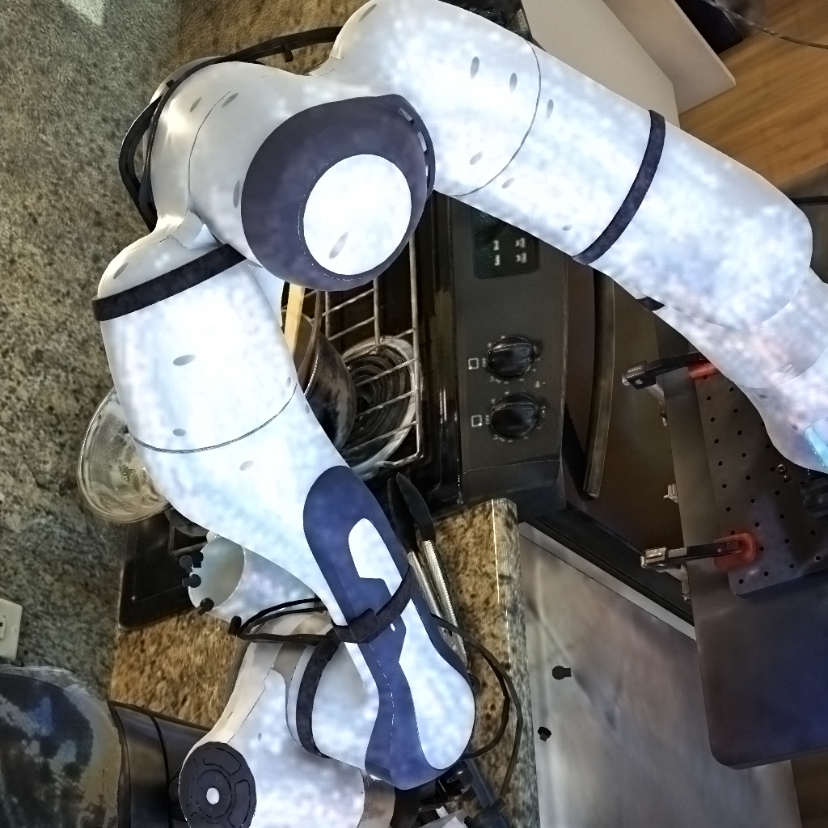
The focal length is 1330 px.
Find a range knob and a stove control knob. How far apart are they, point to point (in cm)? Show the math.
Range knob: pixel (504, 352), depth ~ 149.2 cm
Stove control knob: pixel (509, 410), depth ~ 145.1 cm
Difference in the image plane ~ 6.5 cm
Depth difference = 149.2 - 145.1 = 4.1 cm
Straight-line distance = sqrt(difference in the image plane**2 + depth difference**2) = sqrt(6.5**2 + 4.1**2) = 7.7 cm
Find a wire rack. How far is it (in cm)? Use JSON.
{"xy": [420, 439], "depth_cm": 149.5}
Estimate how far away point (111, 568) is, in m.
1.77
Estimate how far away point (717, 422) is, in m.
1.33
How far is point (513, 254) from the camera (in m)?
1.58
